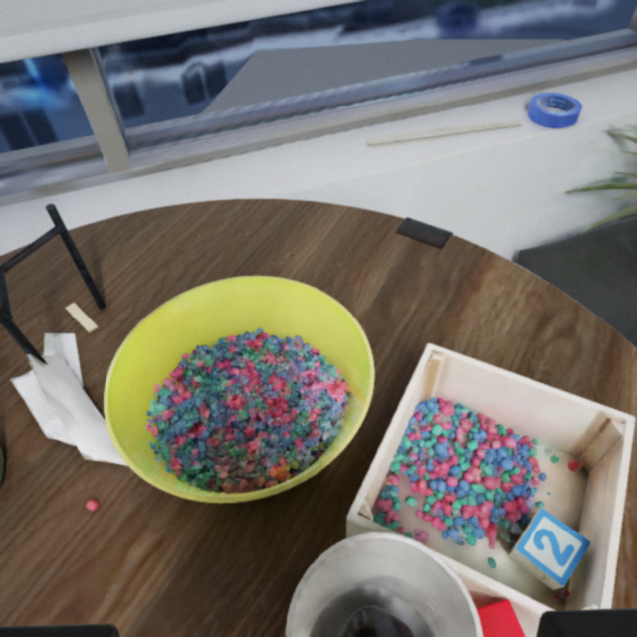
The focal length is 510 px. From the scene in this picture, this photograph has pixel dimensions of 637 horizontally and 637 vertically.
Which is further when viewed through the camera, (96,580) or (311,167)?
(311,167)

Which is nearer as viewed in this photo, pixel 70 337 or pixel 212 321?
pixel 212 321

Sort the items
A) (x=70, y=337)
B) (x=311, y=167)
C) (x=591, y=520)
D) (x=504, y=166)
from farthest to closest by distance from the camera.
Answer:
(x=504, y=166) → (x=311, y=167) → (x=70, y=337) → (x=591, y=520)

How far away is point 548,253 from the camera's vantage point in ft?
3.820

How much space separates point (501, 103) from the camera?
1066 mm

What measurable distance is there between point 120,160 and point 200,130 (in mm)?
176

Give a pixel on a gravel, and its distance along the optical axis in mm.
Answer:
(252, 406), 364 mm

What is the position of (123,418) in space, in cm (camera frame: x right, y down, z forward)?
(-12.5, 6.4, 33.0)

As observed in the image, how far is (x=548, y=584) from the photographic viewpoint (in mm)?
296

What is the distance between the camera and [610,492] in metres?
0.289

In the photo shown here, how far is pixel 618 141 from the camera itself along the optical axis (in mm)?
1067

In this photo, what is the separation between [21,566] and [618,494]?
1.182 feet

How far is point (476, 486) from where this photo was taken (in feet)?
1.104

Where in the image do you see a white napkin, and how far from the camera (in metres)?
(70, 418), 0.362 metres

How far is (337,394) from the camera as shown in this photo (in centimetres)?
34.9

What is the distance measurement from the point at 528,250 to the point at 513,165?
23.7 cm

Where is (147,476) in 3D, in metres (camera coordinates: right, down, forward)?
(-0.097, 0.089, 0.291)

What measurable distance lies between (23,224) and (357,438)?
767 mm

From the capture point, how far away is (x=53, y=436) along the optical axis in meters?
0.380

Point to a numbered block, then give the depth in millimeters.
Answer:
(541, 536), 289 millimeters

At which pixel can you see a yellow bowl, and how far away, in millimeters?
(125,429), 324 millimeters
